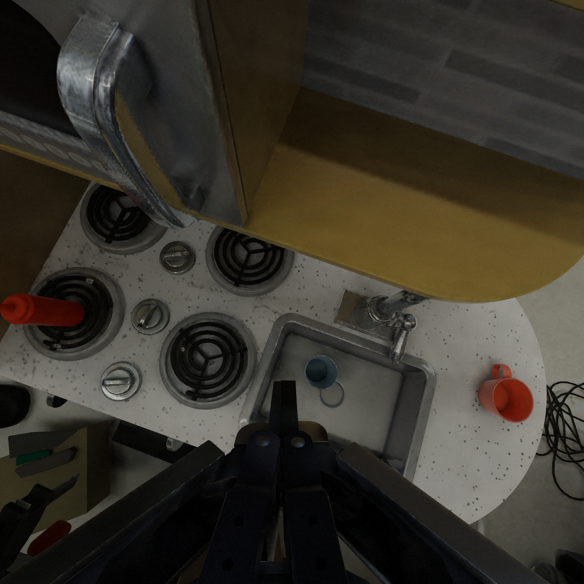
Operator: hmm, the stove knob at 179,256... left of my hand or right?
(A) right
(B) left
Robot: B
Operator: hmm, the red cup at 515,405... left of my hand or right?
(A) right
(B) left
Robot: A
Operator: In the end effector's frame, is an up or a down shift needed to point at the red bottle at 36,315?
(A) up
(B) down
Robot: B
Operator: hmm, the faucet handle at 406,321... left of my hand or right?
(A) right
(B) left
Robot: A
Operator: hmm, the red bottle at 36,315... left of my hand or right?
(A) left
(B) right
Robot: A
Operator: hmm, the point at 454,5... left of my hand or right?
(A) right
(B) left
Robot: A
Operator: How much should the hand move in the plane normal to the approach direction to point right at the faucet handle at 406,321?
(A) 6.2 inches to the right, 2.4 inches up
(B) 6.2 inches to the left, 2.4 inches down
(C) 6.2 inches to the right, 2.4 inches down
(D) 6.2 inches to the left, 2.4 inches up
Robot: C
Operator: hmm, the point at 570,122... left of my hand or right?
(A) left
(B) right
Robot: B
